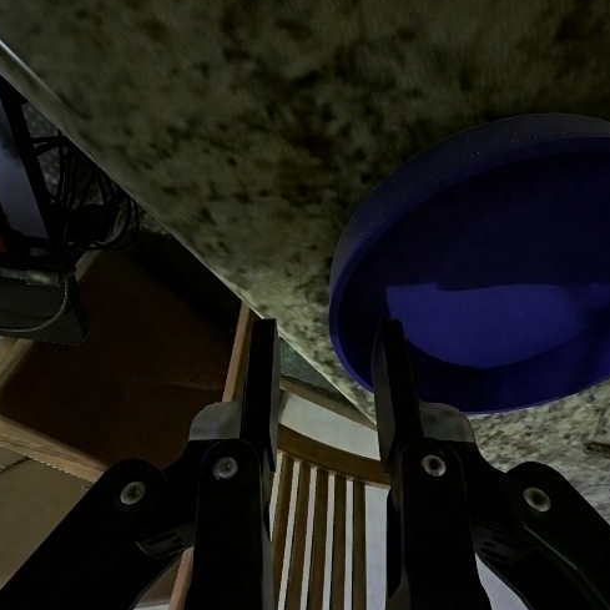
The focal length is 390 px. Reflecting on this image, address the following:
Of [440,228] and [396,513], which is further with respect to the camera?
[440,228]

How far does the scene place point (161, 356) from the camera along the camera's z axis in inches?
45.29

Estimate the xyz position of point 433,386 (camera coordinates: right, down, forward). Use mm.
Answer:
(57, 36, 171)

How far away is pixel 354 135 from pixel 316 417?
4.074 ft

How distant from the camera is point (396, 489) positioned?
0.291 feet

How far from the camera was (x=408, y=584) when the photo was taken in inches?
2.43

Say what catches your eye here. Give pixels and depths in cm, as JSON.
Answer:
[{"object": "wooden chair", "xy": [321, 455], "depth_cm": 80.1}]

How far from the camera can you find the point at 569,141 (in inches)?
3.38

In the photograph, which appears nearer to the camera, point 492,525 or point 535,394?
point 492,525

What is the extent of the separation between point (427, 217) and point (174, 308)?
124.0 centimetres

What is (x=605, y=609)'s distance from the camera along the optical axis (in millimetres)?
61

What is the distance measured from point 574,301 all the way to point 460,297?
4.4 cm

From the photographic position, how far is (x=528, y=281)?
140 mm

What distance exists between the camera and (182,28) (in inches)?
3.67

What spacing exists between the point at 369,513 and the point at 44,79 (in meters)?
1.077

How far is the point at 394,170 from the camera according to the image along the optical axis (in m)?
0.113

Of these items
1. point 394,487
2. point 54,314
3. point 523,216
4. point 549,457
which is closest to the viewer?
point 394,487

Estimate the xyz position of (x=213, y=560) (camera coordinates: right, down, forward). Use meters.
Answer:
(-0.015, 0.043, 0.065)
